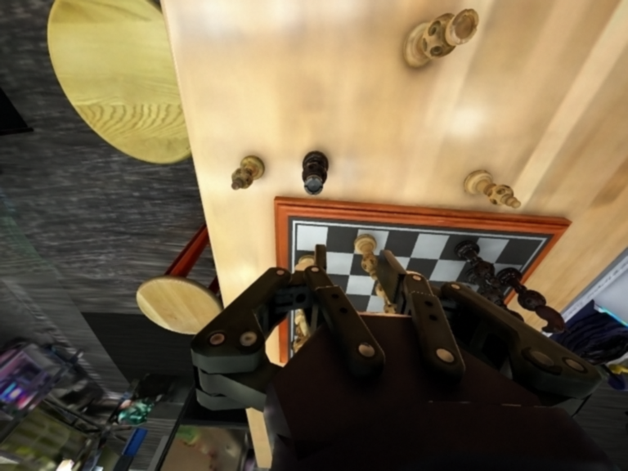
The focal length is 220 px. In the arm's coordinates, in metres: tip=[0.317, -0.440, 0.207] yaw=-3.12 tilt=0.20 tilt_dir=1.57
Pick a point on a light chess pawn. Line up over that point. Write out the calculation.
Light chess pawn: pixel (497, 196)
Going straight down, the gripper lands at: (339, 192)
Offset right in the image ≈ 0.155 m
Offset up in the image ≈ 0.030 m
Image right, in the arm's axes = (cos(yaw), sin(yaw)) = (cos(-3.12), sin(-3.12)) = (-1.000, -0.022)
Image up, in the arm's axes = (-sin(yaw), cos(yaw)) = (0.022, -1.000)
Move = offset right × image right + offset up × image up = 0.155 × (-1.000, -0.022) + 0.030 × (0.022, -1.000) = (-0.154, -0.033) m
New position = tip + move = (0.317, -0.440) + (-0.154, -0.033) = (0.163, -0.473) m
Length of the move = √((-0.154)² + (-0.033)²) = 0.157 m
Lined up already (within 0.02 m)? 0.157 ≥ 0.02, so no
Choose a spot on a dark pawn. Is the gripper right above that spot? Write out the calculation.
Dark pawn: pixel (482, 272)
Going straight down, the gripper lands at: (339, 192)
Offset right in the image ≈ 0.168 m
Offset up in the image ≈ -0.054 m
Image right, in the arm's axes = (cos(yaw), sin(yaw)) = (cos(-3.12), sin(-3.12)) = (-1.000, -0.022)
Image up, in the arm's axes = (-sin(yaw), cos(yaw)) = (0.022, -1.000)
Move = offset right × image right + offset up × image up = 0.168 × (-1.000, -0.022) + (-0.054) × (0.022, -1.000) = (-0.169, 0.050) m
New position = tip + move = (0.317, -0.440) + (-0.169, 0.050) = (0.148, -0.390) m
Length of the move = √((-0.169)² + 0.050²) = 0.176 m
Lined up (within 0.02 m)? 0.176 ≥ 0.02, so no
